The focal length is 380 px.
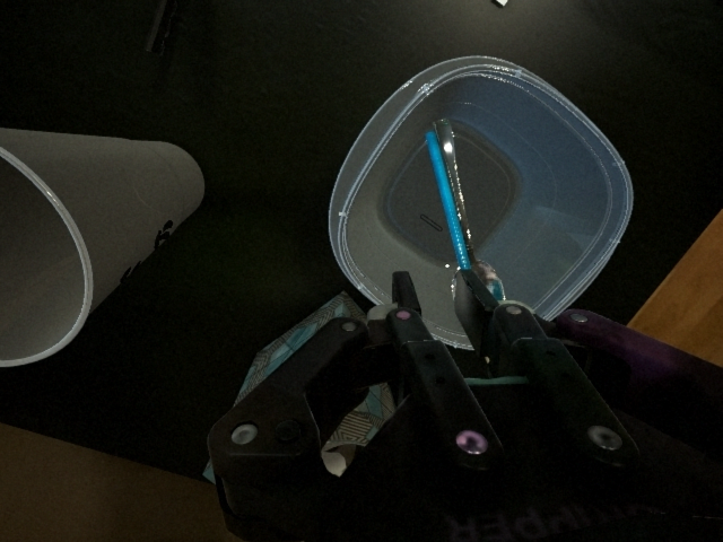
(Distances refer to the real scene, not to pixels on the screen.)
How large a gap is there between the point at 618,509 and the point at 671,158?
33.2 centimetres

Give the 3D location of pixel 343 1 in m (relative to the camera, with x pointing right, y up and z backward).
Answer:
(-0.012, 0.181, -0.256)

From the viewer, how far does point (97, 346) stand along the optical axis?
1.163 ft

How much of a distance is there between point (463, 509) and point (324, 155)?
0.873 ft

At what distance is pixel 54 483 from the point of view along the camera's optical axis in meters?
0.369

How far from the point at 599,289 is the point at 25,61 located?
1.585 ft

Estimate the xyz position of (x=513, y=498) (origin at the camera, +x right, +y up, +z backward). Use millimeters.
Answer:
(27, -41, -68)

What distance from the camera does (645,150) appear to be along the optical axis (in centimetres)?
29.5

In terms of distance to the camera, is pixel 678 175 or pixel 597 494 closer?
pixel 597 494

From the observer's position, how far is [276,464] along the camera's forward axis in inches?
3.01

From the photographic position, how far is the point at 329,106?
280 mm

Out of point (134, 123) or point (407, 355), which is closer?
point (407, 355)

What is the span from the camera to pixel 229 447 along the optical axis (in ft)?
0.254

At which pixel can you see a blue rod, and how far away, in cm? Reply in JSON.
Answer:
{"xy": [445, 194], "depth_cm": 26.9}

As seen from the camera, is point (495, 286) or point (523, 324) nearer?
point (523, 324)

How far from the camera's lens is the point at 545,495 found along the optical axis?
0.068m

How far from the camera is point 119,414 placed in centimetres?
38.5

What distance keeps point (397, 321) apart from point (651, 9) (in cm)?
30.4

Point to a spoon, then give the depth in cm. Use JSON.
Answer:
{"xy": [485, 274], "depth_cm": 27.2}
